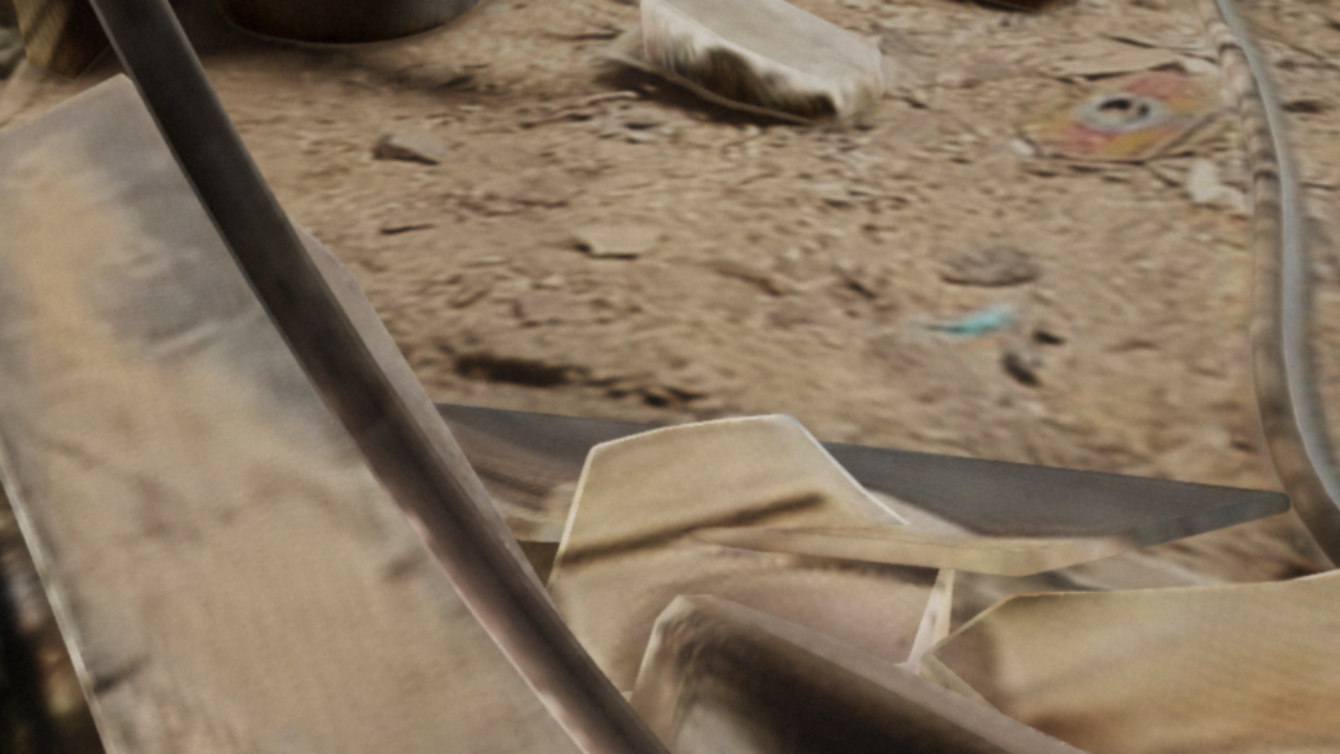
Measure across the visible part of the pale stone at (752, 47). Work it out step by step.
True size ≈ 8.5 cm
Edge pixels: (641, 11), (883, 91)
Apparent size = √((883 - 641)² + (91 - 11)²) = 255 px
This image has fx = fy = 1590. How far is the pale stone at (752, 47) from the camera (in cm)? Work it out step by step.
Depth = focal length × true size / apparent size = 1590 × 8.5 / 255 = 53.0 cm
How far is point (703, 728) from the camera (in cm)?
18.8
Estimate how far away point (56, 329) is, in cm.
29.8
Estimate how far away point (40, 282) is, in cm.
31.4
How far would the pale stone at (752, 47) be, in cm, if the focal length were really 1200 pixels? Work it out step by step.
Depth = focal length × true size / apparent size = 1200 × 8.5 / 255 = 40.0 cm
